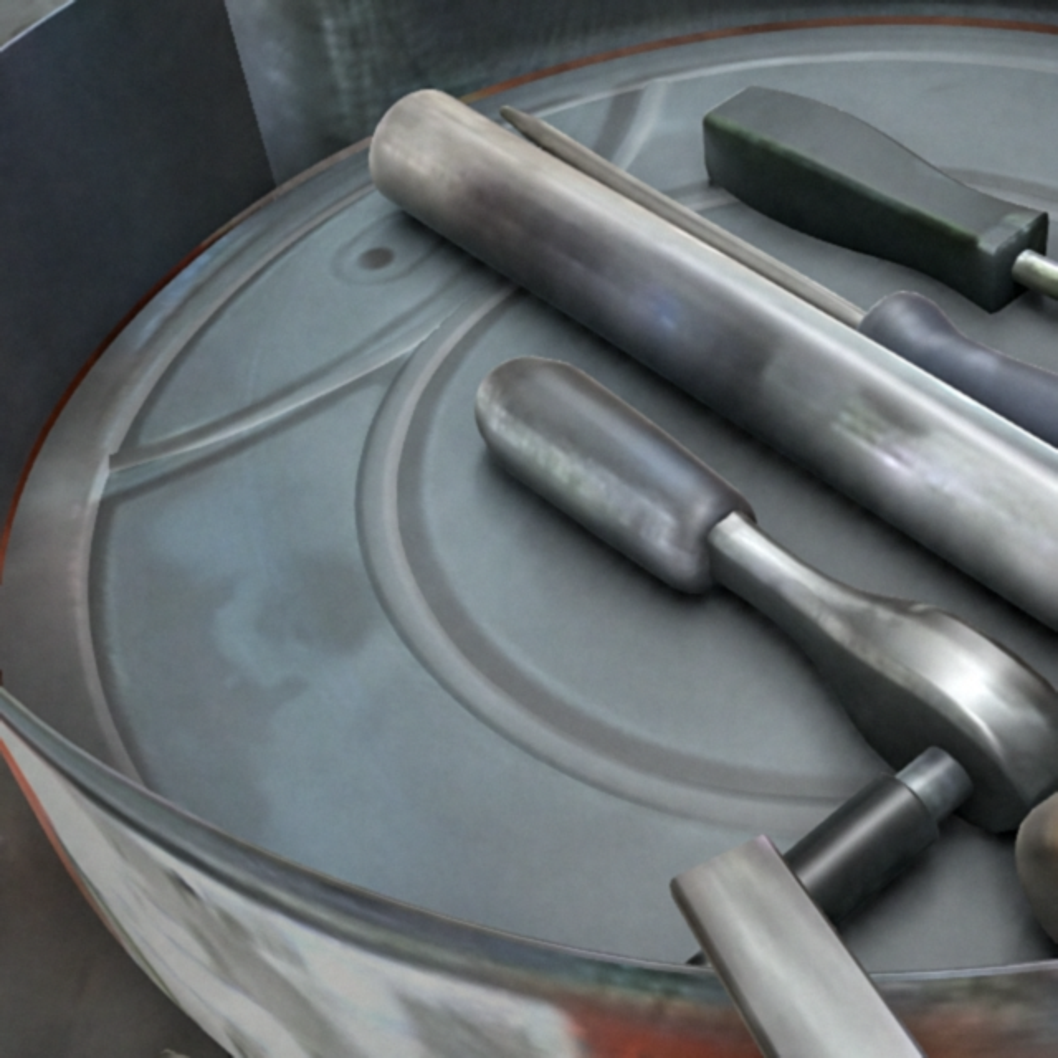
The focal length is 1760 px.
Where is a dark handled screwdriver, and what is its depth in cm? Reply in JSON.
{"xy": [850, 177], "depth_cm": 35.8}
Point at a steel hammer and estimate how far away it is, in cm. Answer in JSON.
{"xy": [867, 409], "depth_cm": 29.8}
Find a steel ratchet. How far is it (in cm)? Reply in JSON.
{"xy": [938, 710], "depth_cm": 25.2}
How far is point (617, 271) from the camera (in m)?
0.337
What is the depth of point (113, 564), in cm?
33.0
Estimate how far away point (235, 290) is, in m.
0.390
